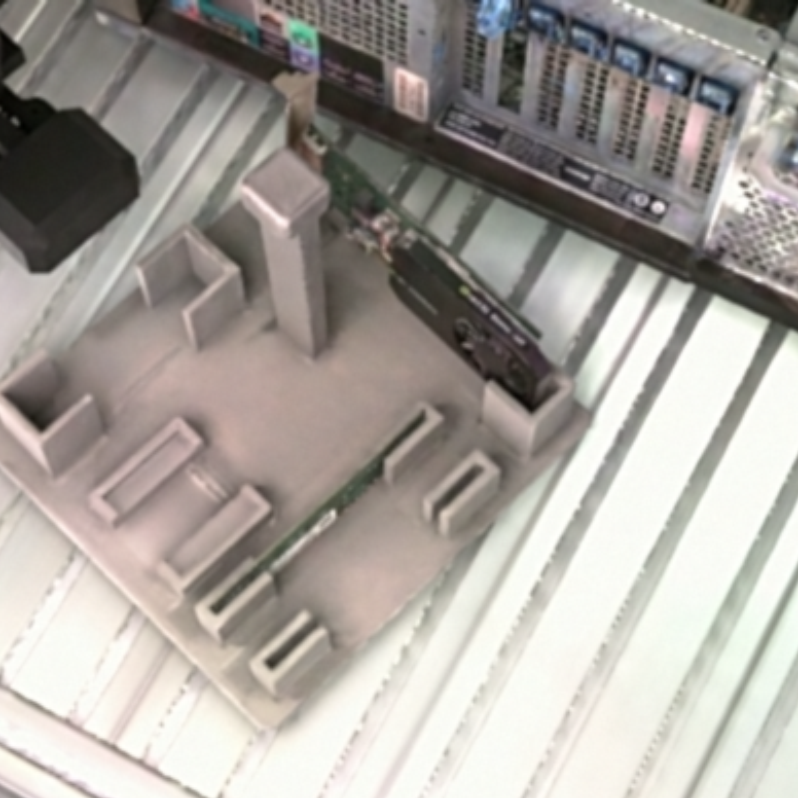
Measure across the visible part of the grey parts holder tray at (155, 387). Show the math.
True size ~ 20.4 cm
Edge pixels: (135, 267), (433, 577)
Size in pixels = sqrt((433 - 135)**2 + (577 - 267)**2) = 430 px
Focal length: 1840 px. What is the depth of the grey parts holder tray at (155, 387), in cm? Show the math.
Distance from the camera = focal length * true size / size in pixels = 1840 * 20.4 / 430 = 87.3 cm
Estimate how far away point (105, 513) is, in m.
0.85
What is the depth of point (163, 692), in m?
0.85
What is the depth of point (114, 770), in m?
0.83
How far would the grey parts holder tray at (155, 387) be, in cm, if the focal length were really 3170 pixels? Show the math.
Distance from the camera = focal length * true size / size in pixels = 3170 * 20.4 / 430 = 150.4 cm
